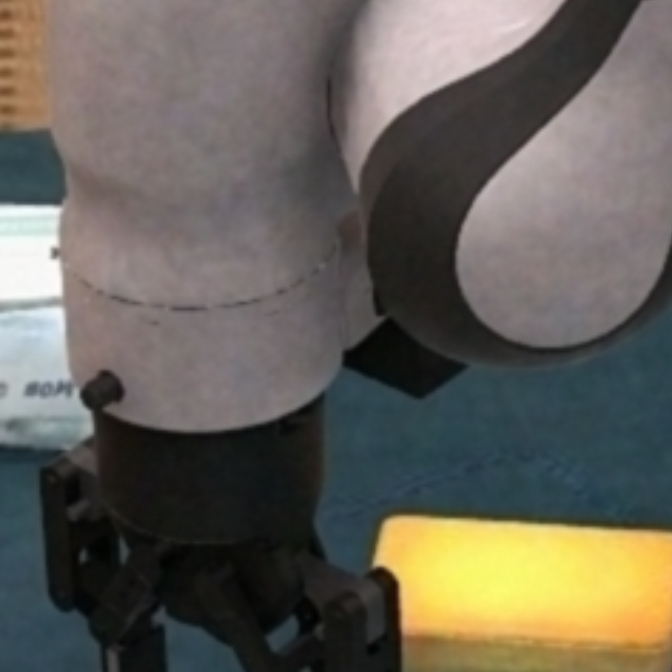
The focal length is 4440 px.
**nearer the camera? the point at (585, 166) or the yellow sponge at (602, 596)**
The point at (585, 166).

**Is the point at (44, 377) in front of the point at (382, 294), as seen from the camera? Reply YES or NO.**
NO.

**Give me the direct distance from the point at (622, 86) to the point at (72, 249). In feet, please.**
0.7 feet.

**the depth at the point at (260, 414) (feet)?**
4.5 feet.

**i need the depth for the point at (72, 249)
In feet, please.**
4.5 feet.

